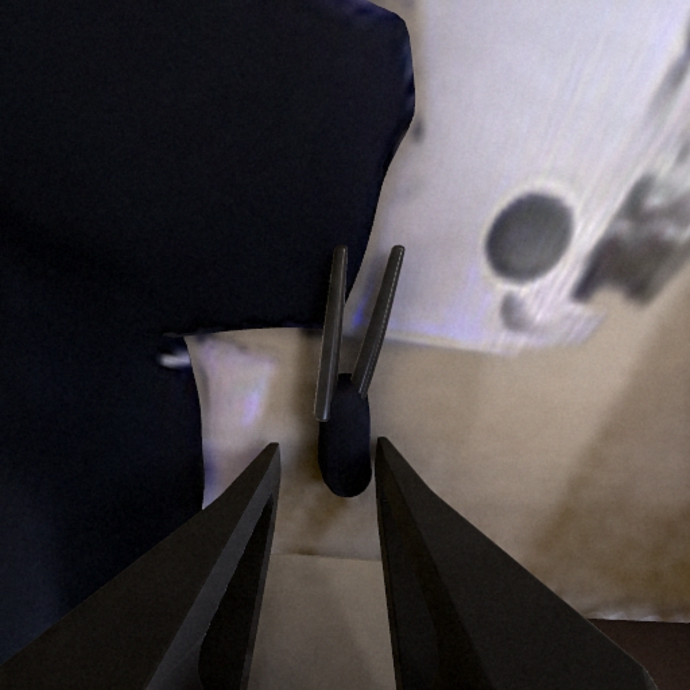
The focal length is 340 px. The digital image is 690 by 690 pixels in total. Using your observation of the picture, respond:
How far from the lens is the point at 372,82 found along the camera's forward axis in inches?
2.83

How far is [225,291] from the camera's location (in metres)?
0.09

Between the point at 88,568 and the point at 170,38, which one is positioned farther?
the point at 88,568

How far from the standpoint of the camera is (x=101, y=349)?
88mm

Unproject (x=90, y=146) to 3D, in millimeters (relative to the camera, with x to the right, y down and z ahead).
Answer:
(-49, -39, 67)

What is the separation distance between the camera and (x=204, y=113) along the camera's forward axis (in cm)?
6.7

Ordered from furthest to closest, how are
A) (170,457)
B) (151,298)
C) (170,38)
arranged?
(170,457)
(151,298)
(170,38)

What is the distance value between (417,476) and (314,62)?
0.09m

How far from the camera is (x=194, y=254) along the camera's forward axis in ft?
0.26

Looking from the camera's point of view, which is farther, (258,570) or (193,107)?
(258,570)

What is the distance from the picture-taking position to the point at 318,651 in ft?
0.34

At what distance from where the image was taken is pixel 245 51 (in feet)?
0.21

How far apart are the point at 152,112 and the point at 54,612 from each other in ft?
0.45

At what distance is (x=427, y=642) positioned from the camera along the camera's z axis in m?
0.08

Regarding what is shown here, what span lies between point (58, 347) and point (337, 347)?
2.71 inches

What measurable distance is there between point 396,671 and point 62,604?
0.10m

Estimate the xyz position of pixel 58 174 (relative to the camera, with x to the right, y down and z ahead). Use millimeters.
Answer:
(-57, -34, 68)
